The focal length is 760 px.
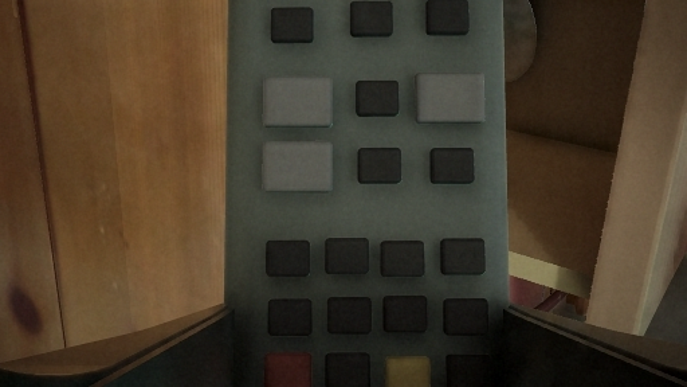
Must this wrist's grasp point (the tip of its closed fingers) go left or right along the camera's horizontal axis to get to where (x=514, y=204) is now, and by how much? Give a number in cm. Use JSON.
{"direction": "right", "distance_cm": 7.3}

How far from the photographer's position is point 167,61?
20.4 cm

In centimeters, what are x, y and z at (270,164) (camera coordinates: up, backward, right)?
(0.4, -11.7, -1.1)

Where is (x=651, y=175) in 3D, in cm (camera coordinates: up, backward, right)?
(0.6, -23.8, 9.6)

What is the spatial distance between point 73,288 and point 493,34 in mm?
195

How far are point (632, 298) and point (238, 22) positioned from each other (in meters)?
0.185

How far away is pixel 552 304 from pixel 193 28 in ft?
0.720

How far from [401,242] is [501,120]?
0.082ft

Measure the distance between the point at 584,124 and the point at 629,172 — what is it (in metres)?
0.171

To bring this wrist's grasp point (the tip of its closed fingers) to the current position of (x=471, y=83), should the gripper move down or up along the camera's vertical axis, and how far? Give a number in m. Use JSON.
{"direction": "up", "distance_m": 0.039}

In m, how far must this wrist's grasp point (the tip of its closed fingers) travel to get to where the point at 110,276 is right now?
0.145

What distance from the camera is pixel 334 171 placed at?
11.9 centimetres

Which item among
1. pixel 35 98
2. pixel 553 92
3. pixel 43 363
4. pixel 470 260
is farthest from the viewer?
pixel 553 92

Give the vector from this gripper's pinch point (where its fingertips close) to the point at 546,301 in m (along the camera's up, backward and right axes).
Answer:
(-0.026, -0.213, 0.088)

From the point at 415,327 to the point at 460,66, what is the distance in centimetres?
4.1

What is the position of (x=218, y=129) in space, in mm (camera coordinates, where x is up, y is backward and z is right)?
(17, -202, -33)

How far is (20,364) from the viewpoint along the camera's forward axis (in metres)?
0.066

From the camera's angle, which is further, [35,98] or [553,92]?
[553,92]

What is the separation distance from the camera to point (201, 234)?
219 millimetres

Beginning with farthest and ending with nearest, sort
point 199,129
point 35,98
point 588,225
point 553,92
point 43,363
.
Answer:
point 553,92 > point 588,225 > point 35,98 > point 199,129 > point 43,363

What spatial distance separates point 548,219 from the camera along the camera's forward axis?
32.4cm

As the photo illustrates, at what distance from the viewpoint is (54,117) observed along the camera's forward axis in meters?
0.239

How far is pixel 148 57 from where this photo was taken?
0.207 meters

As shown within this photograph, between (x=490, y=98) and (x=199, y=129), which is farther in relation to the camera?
(x=199, y=129)

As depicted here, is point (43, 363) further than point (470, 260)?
No

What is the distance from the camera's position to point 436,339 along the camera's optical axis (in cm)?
11.6

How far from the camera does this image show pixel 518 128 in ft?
1.399
